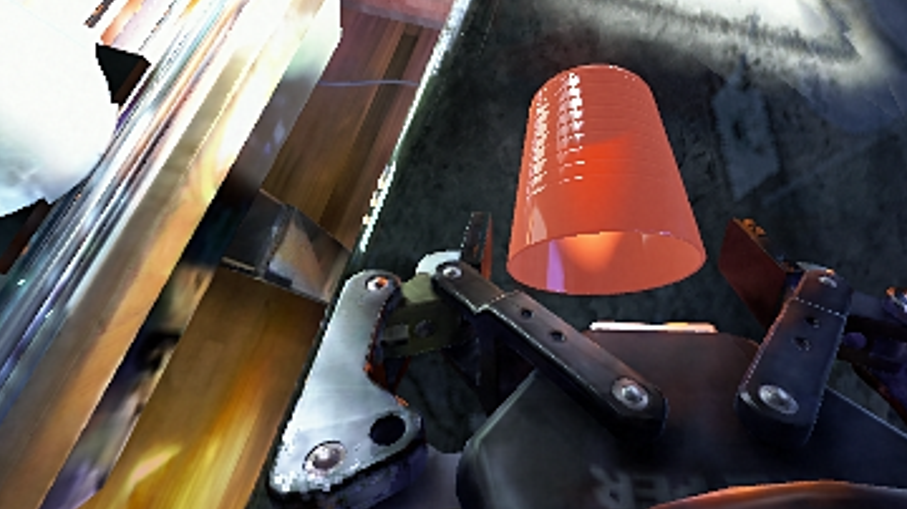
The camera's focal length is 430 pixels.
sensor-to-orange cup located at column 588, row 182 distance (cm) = 14.7
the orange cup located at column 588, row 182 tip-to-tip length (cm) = 10.3
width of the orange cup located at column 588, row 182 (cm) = 6.2
